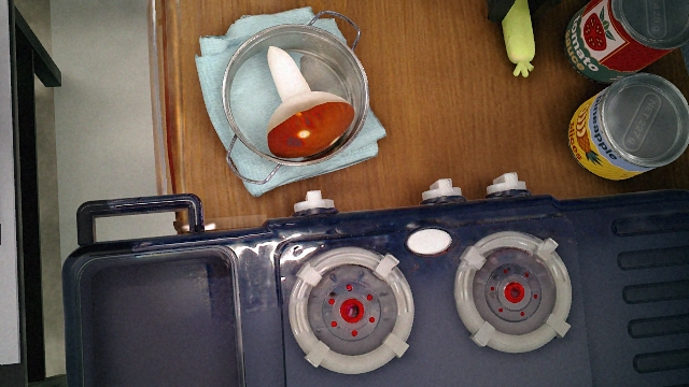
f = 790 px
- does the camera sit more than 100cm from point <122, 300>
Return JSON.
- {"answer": false}
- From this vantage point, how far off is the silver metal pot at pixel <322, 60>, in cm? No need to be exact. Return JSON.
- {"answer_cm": 58}
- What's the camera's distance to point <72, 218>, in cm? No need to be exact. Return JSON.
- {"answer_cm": 121}
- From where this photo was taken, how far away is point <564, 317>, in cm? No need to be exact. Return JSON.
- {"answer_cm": 52}
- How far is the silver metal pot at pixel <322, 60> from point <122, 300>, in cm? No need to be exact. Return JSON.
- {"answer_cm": 22}
